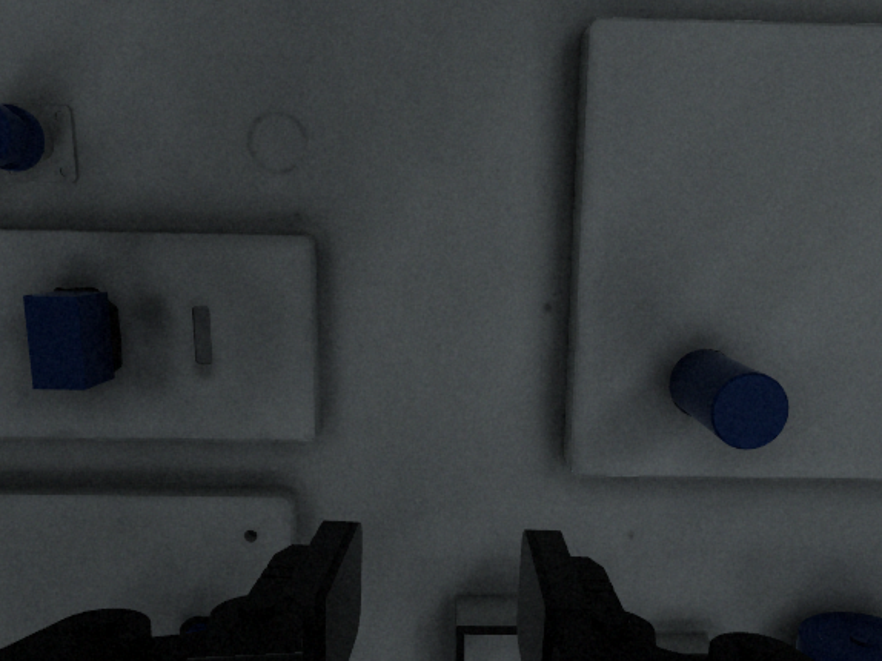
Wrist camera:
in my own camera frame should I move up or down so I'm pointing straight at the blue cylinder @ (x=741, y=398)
Up.
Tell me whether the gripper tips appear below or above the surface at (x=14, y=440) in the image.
Below.
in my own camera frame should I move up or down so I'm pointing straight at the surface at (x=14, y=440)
Up.
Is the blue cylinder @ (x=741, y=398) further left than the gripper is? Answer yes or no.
No.
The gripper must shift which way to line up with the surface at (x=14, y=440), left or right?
Left.
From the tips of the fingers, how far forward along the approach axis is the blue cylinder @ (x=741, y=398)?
24 mm.
